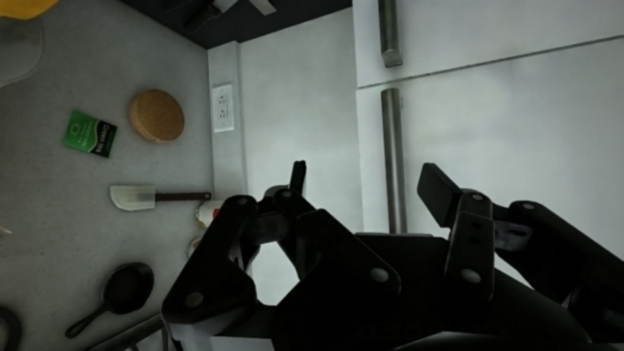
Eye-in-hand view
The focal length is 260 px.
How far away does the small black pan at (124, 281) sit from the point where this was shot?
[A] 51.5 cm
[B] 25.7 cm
[A]

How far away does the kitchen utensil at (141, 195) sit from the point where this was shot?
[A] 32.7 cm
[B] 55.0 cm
[B]

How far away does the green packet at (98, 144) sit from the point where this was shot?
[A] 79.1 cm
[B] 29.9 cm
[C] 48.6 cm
[C]

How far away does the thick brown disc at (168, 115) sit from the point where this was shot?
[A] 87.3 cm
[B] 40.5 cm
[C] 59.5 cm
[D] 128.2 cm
[C]

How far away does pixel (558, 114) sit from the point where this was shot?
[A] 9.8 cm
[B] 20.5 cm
[B]

